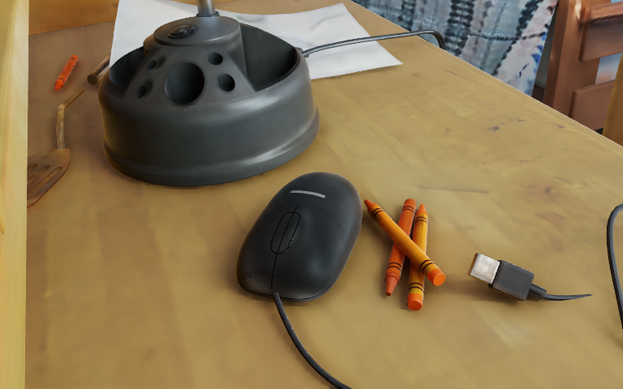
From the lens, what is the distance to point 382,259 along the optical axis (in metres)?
0.344

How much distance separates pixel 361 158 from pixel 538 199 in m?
0.127

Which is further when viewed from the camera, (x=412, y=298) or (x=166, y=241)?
(x=166, y=241)

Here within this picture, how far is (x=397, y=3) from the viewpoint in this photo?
80.65 inches

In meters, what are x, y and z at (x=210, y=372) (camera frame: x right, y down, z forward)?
(-0.047, 0.084, 0.283)

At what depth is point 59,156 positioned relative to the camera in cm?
47.3

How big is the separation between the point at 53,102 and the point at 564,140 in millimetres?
454

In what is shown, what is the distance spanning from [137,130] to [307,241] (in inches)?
6.61

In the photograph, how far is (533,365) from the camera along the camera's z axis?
0.274 m

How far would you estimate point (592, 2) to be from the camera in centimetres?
139.2

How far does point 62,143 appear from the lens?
1.596 feet

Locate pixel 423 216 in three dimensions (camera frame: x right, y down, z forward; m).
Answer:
(0.068, 0.013, 0.364)

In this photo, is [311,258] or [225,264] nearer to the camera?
[311,258]

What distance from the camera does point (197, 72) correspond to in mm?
418

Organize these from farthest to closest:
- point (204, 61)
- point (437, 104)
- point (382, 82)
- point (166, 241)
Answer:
1. point (382, 82)
2. point (437, 104)
3. point (204, 61)
4. point (166, 241)

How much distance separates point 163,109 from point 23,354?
0.323 m

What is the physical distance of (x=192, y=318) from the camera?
314 mm
